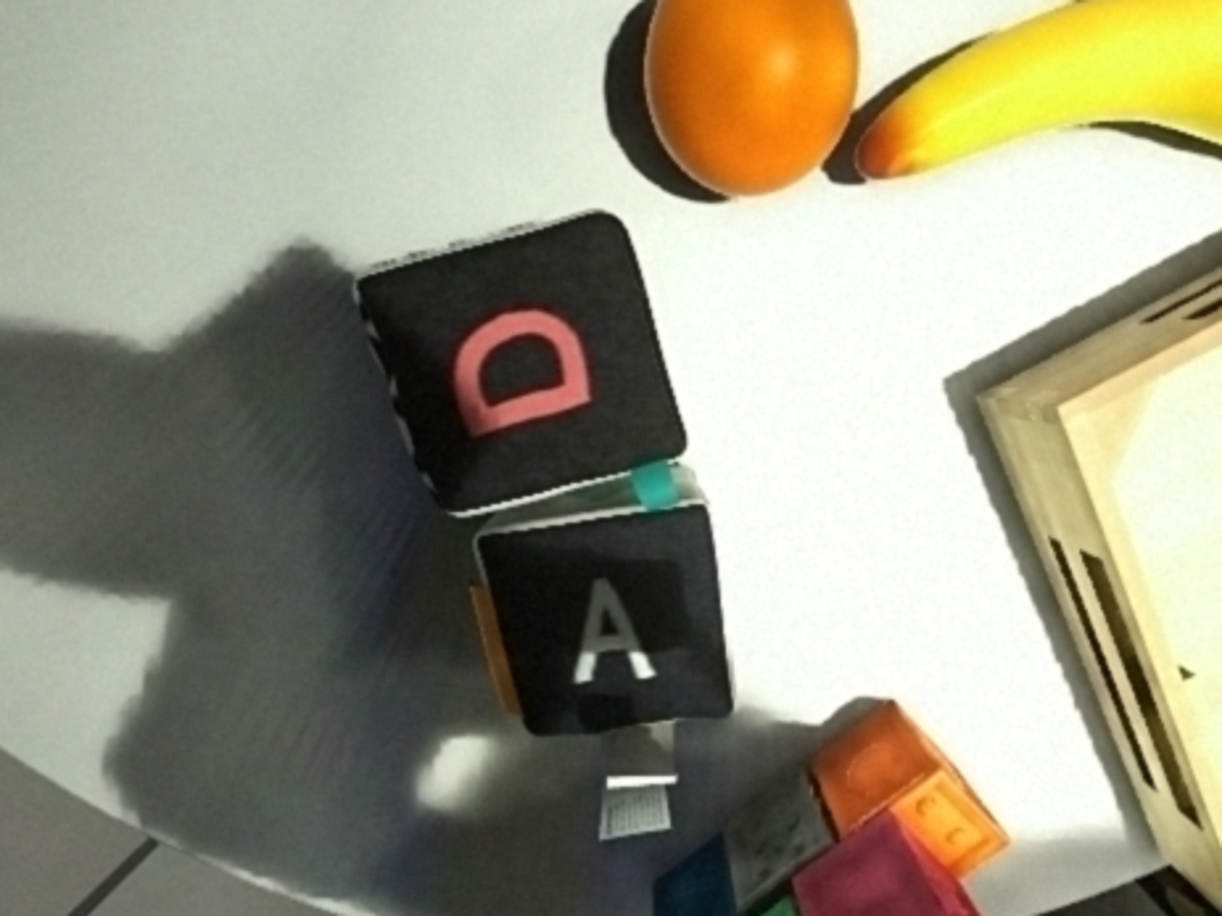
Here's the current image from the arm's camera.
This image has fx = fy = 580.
Between the grey block located at (766, 840) and the pink block located at (848, 901), which is further from where the shot was taken?
The grey block
Find the true width of the black white cube located at (476, 336).
About 8.1 centimeters
How far apart, point to point, are the pink block located at (848, 901) and the orange fruit located at (742, 106)?
About 27.7 centimeters
Say which is more distant from the camera: the yellow banana located at (1080, 69) or the orange block located at (940, 809).
The orange block
